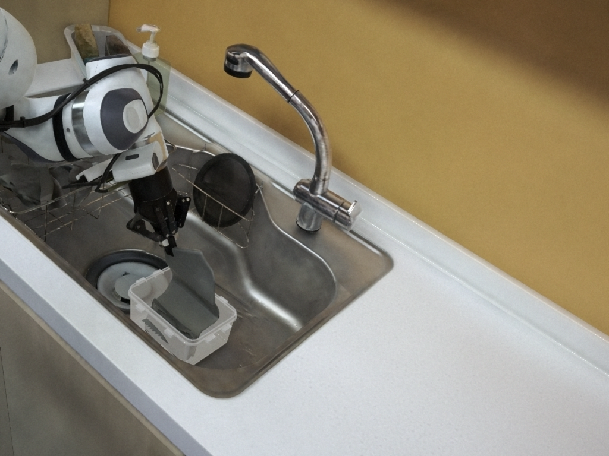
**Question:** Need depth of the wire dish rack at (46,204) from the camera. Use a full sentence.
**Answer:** The distance from the camera to the wire dish rack at (46,204) is 106.7 centimeters.

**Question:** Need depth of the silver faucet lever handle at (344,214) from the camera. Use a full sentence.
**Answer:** The distance from the camera to the silver faucet lever handle at (344,214) is 111.4 centimeters.

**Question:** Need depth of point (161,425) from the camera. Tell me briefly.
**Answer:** The distance from the camera to point (161,425) is 80.1 centimeters.

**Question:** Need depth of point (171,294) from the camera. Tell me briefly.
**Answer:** The distance from the camera to point (171,294) is 113.2 centimeters.

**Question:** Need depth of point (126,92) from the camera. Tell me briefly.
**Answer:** The distance from the camera to point (126,92) is 89.5 centimeters.

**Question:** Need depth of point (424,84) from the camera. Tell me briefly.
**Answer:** The distance from the camera to point (424,84) is 107.4 centimeters.

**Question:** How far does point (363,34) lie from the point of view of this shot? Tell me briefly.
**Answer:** The camera is separated from point (363,34) by 111.0 centimeters.

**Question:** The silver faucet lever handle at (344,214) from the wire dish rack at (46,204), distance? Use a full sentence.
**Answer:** The direct distance between the silver faucet lever handle at (344,214) and the wire dish rack at (46,204) works out to 53.2 centimeters.

